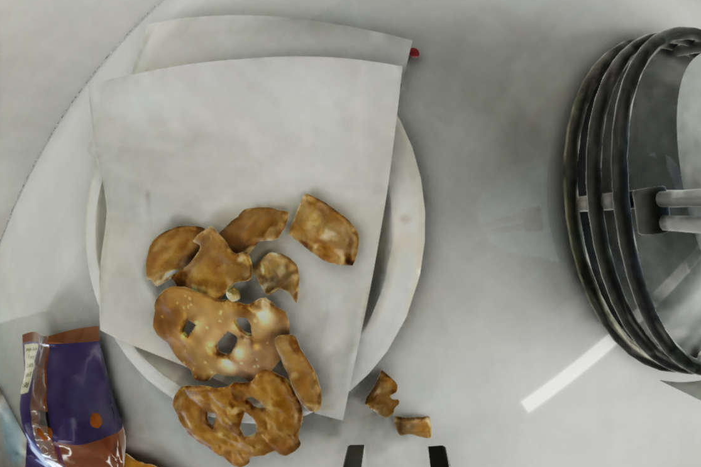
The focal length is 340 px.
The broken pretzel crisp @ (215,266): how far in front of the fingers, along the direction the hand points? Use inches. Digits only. 0.4
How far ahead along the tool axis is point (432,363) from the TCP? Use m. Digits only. 0.022
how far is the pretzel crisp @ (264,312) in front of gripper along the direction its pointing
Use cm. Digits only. 0.5
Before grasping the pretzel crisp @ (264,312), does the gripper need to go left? Yes
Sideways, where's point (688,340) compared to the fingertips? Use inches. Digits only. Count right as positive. +5.7
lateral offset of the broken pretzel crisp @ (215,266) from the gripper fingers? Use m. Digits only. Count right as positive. -0.062
